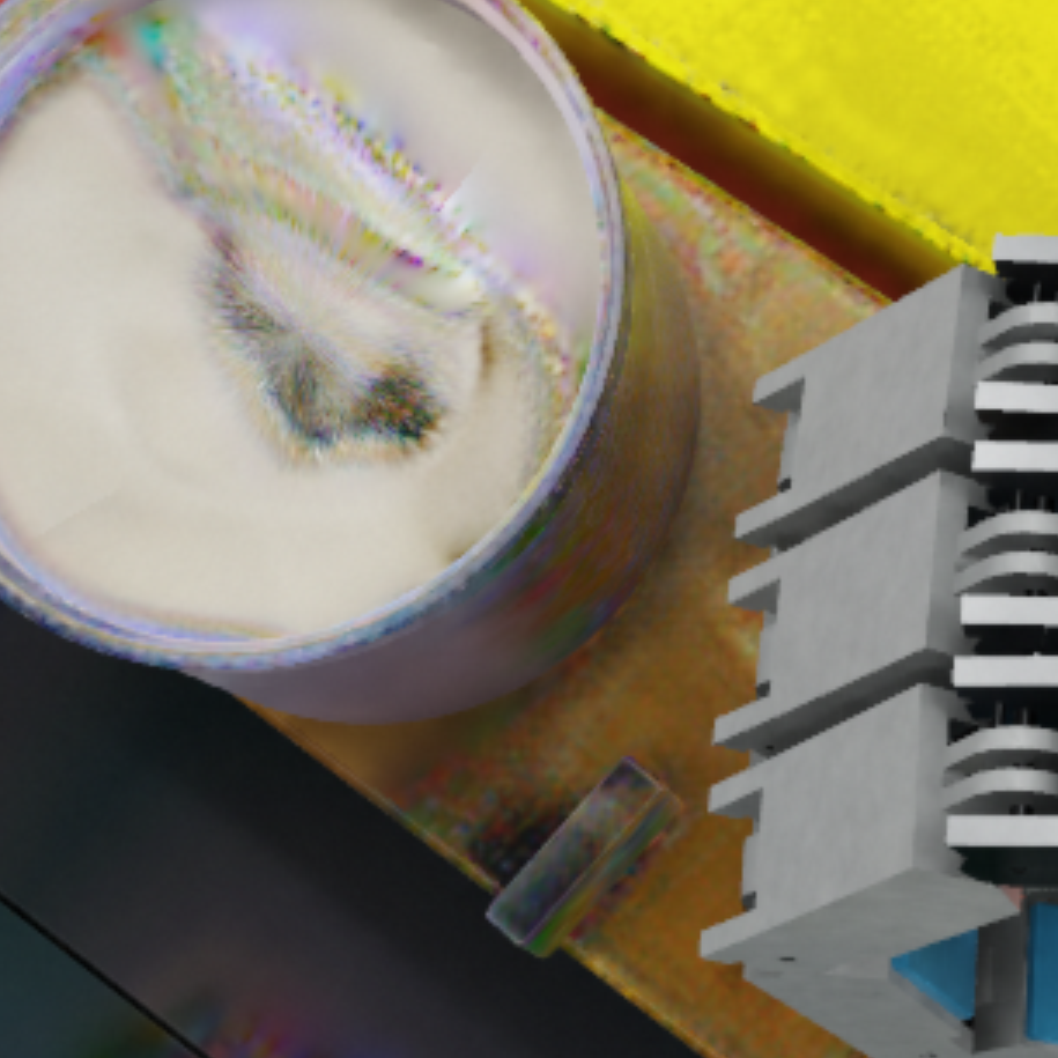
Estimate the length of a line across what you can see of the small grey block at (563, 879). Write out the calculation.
True span ≈ 3.8 cm
Endpoints: (511, 939), (656, 777)
Apparent span = √((656 - 511)² + (939 - 777)²) = 217 px
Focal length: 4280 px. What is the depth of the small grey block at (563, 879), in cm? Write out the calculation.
Depth = focal length · true span / apparent span = 4280 · 3.8 / 217 = 74.9 cm
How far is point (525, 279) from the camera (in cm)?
73.0
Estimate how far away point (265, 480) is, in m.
0.737
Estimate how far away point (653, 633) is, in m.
0.783
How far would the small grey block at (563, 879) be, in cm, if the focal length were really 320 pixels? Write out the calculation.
Depth = focal length · true span / apparent span = 320 · 3.8 / 217 = 5.6 cm
